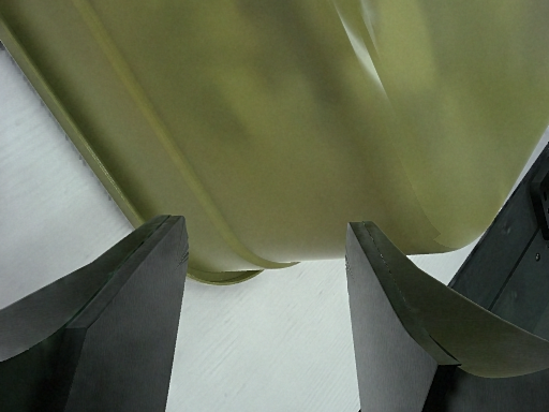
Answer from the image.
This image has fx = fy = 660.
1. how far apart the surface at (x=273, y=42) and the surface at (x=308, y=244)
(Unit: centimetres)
10.0cm
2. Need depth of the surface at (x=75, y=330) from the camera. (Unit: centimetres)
8.4cm
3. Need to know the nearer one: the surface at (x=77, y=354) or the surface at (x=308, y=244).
the surface at (x=77, y=354)
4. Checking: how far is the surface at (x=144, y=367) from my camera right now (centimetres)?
11.5cm
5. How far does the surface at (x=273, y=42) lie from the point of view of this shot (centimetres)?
22.4cm
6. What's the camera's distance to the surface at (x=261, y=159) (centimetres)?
26.6cm
